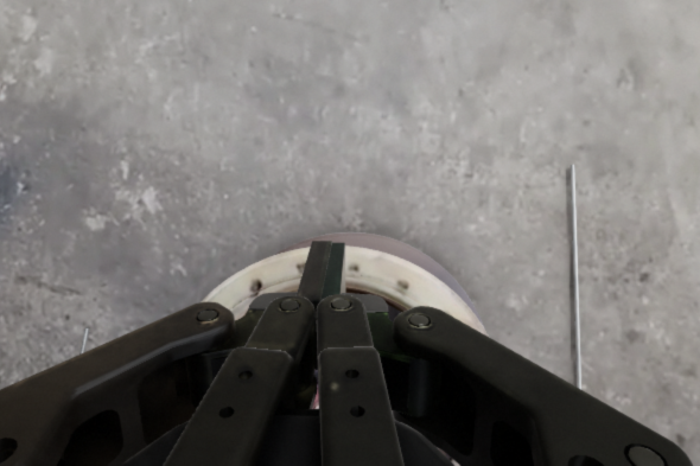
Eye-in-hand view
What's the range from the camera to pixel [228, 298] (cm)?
Approximately 23.1cm

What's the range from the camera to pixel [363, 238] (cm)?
Approximately 28.3cm

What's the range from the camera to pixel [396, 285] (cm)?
Approximately 22.9cm

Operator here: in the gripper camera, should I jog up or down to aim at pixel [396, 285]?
Down

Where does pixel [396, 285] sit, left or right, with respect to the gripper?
Right

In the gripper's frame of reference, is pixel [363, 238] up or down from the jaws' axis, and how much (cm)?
Down: 4.0cm

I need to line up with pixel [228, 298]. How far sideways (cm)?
Left: 5.2cm

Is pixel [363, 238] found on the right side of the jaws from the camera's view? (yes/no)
Yes

